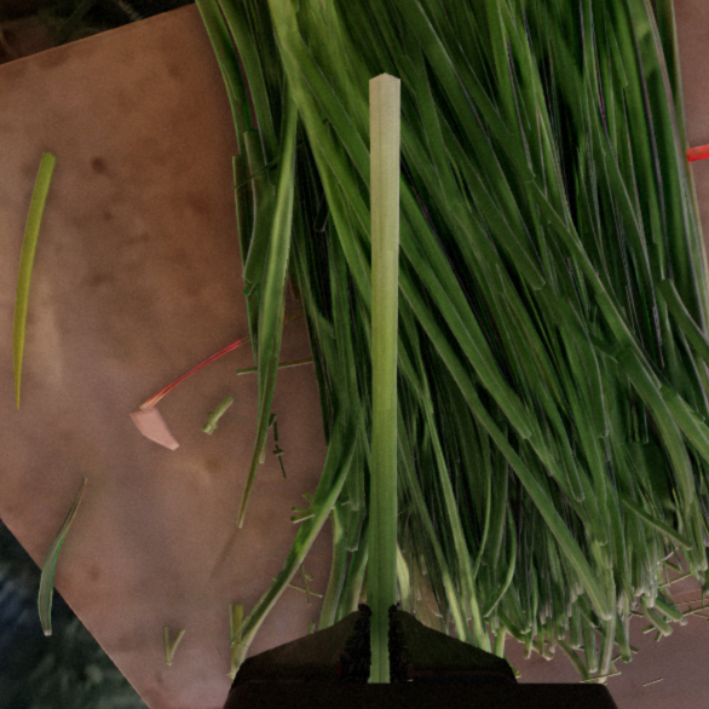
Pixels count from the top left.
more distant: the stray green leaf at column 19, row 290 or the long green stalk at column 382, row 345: the stray green leaf
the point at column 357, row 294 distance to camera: 25.0 cm
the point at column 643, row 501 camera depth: 30.8 cm
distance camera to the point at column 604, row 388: 27.1 cm
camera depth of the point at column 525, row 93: 21.3 cm
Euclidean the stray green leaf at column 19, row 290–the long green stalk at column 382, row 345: 21.3 cm
